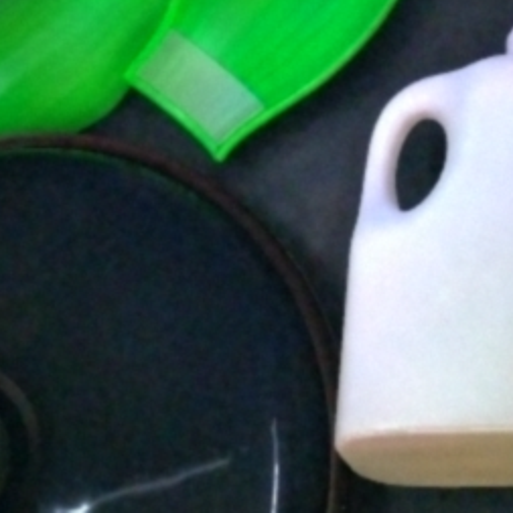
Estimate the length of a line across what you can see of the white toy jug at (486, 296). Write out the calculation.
Physical span ≈ 6.2 cm
Edges: (486, 58), (486, 486)
Span in the image = 486 - 58 = 428 px
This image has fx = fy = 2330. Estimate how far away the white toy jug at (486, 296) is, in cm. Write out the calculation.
Depth = focal length * physical span / span in the image = 2330 * 6.2 / 428 = 33.8 cm
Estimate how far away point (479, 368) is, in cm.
31.6
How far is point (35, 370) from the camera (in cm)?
35.0
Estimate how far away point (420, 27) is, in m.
0.373
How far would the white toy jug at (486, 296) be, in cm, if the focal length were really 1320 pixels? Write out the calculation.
Depth = focal length * physical span / span in the image = 1320 * 6.2 / 428 = 19.1 cm
